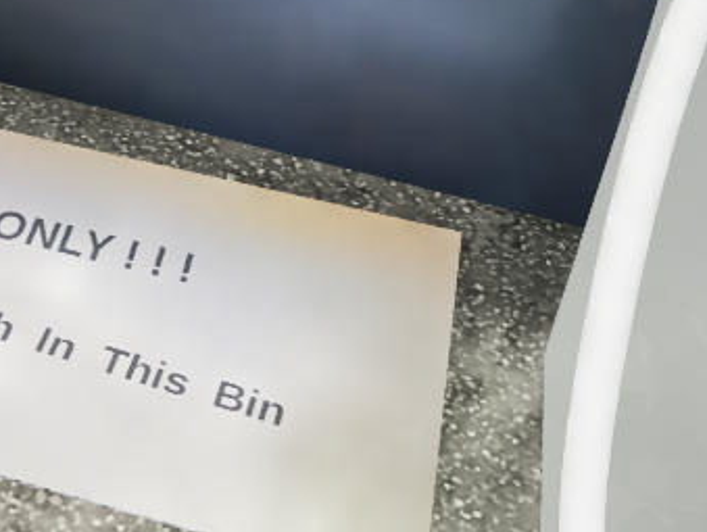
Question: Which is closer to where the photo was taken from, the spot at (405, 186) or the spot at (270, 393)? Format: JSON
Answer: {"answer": "spot at (270, 393)"}

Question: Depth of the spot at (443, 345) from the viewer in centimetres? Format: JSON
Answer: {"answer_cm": 39.5}

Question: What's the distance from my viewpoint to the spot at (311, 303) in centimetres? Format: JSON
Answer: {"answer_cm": 39.6}

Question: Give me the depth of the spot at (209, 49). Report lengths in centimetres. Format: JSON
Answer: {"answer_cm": 41.7}

